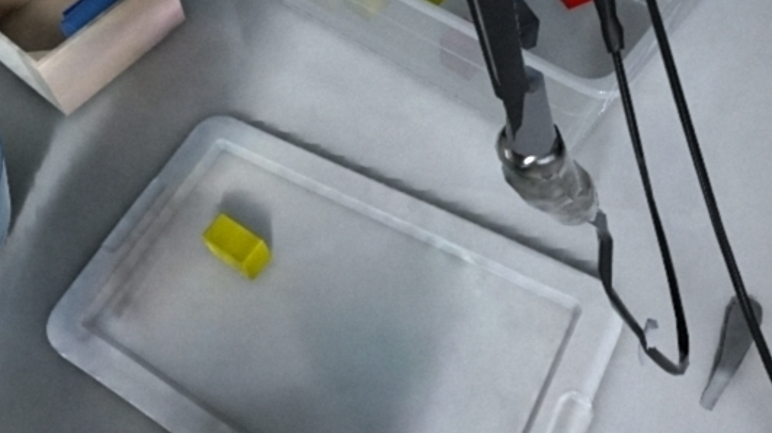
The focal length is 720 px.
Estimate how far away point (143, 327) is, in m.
0.47
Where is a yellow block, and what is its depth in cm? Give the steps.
Pixel: (233, 239)
Edges: (209, 226), (265, 265)
Size in the image = √((265 - 209)² + (265 - 226)²) = 68 px
Physical size ≈ 4.5 cm
Depth = focal length · physical size / size in the image = 720 · 4.5 / 68 = 47.6 cm
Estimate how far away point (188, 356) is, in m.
0.46
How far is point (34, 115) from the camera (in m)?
0.59
